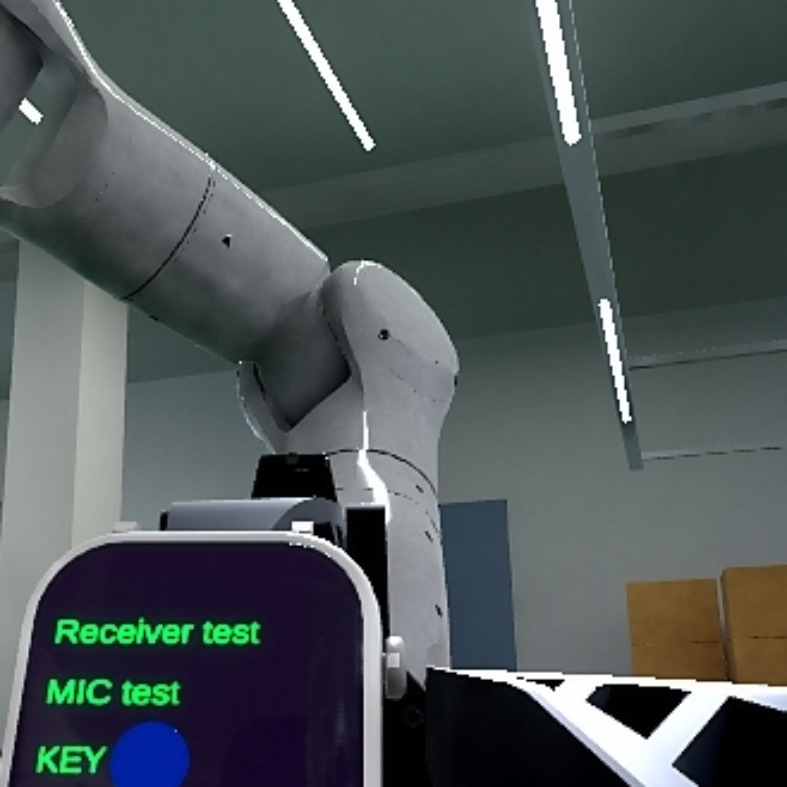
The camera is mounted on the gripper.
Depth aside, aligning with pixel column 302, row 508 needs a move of 0.4 inches to the right and 1.0 inches up.
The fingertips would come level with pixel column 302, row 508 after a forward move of 0.9 inches.
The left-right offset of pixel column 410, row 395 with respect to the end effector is 1.9 inches to the right.
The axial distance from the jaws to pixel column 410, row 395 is 16.4 inches.
